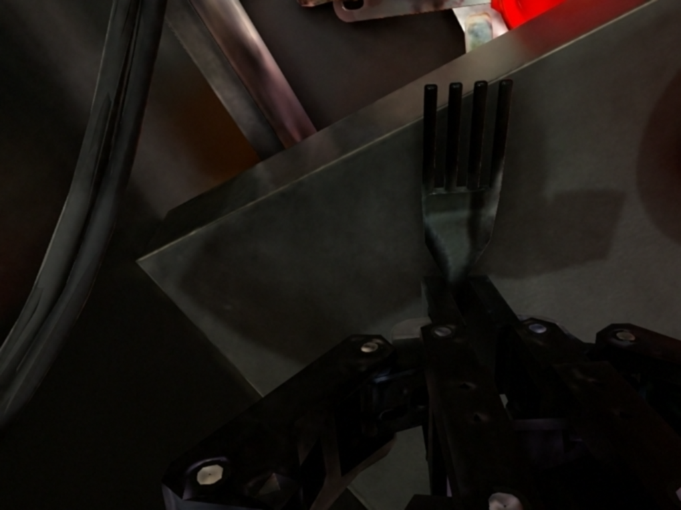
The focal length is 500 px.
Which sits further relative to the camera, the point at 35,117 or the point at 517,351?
the point at 35,117

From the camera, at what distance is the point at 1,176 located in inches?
5.92

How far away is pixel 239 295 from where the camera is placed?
196 millimetres

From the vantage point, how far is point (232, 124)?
0.335 meters

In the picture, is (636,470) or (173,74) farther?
(173,74)

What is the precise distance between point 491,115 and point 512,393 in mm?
82

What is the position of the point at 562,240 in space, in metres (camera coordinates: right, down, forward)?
(0.079, -0.005, 0.178)

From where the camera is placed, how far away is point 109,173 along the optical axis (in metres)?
0.103

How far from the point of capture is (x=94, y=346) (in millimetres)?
158

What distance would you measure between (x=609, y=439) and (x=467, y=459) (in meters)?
0.023

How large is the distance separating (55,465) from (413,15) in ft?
0.826

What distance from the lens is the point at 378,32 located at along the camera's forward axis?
270mm

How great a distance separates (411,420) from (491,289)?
0.170ft

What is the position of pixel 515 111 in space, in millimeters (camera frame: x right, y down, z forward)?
(53, -44, 153)

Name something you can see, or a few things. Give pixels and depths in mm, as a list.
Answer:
- fork (461, 230): 152 mm

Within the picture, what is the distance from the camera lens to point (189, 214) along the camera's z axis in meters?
0.200

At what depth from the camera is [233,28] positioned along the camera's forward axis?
234 mm

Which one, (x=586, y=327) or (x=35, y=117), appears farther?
(x=586, y=327)
